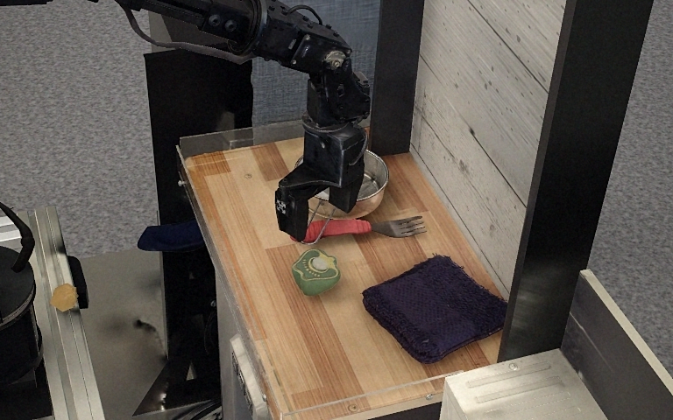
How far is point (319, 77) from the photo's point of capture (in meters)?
0.86

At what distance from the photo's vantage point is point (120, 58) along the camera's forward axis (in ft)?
7.37

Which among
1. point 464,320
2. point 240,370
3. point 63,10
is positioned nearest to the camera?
point 464,320

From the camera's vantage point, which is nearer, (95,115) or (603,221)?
(603,221)

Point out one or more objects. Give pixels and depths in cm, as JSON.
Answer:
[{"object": "dark purple cloth", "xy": [448, 312], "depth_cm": 96.7}]

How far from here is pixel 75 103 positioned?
2.11m

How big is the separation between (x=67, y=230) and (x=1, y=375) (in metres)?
0.97

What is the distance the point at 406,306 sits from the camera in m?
0.97

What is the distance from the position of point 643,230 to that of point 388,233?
3.104 ft

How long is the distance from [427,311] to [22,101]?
1.38 meters

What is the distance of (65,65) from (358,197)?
1.29m

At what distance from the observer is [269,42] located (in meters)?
0.82

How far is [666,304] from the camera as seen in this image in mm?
1732

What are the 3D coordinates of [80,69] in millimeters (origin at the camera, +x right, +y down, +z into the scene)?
(-528, -290, 2208)

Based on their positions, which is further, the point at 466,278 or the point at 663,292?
the point at 663,292

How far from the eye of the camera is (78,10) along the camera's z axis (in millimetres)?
2396

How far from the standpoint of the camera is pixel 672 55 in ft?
7.65

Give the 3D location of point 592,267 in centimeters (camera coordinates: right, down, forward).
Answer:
(42.9, 9.6, 179.4)
